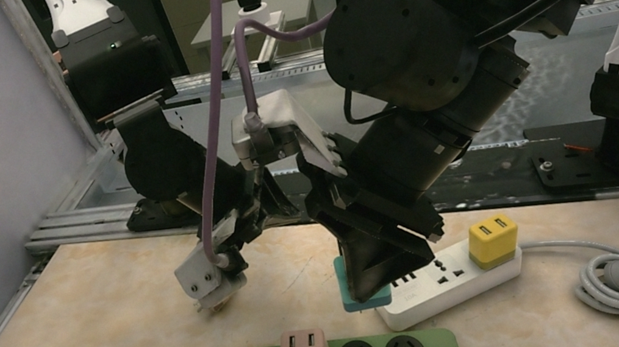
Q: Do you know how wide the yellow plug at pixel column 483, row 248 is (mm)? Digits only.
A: 53
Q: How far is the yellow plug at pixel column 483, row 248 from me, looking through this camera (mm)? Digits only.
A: 456
